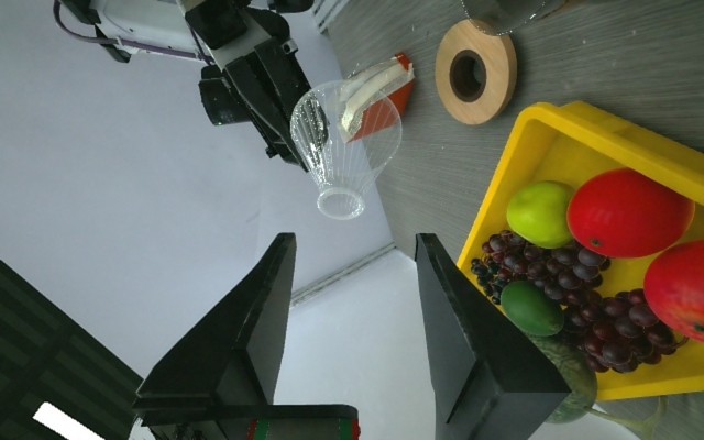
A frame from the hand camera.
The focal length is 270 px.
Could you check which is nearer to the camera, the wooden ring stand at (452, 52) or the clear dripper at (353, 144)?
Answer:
the clear dripper
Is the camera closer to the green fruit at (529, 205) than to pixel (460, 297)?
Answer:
no
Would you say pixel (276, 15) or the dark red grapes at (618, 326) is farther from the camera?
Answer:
pixel (276, 15)
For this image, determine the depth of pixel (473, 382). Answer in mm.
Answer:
89 mm
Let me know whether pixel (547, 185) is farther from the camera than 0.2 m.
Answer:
yes
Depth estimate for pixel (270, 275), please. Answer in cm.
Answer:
11 cm
